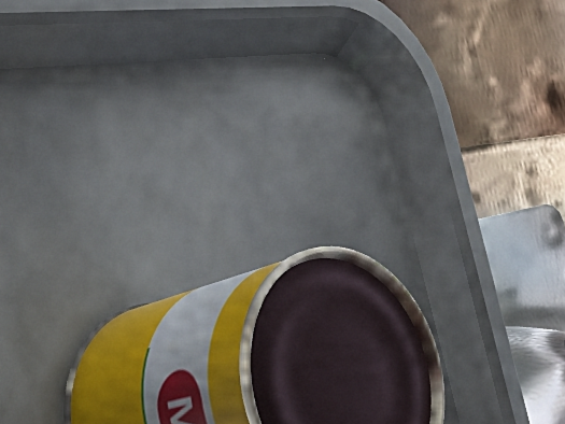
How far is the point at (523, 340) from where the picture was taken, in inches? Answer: 29.9 inches from the camera.
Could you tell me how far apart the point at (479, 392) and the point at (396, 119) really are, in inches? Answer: My estimate is 4.2 inches.
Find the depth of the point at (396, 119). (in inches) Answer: About 23.0 inches.
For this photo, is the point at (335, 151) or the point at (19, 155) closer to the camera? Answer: The point at (19, 155) is the nearer one.
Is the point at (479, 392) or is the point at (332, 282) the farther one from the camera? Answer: The point at (479, 392) is more distant.
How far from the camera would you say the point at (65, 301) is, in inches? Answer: It's 18.6 inches away.
